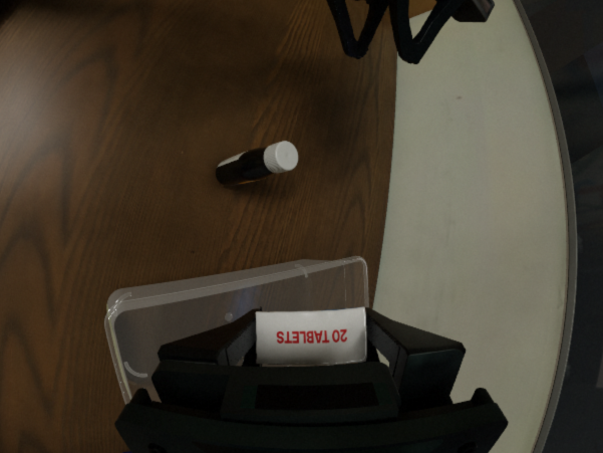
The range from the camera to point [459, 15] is 19.1 cm.
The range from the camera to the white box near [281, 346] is 12.6 cm.
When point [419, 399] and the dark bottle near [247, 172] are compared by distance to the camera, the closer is point [419, 399].
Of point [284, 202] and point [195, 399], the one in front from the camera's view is point [195, 399].
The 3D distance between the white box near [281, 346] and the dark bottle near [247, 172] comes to 21.6 cm.
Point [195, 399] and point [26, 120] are 31.1 cm apart.
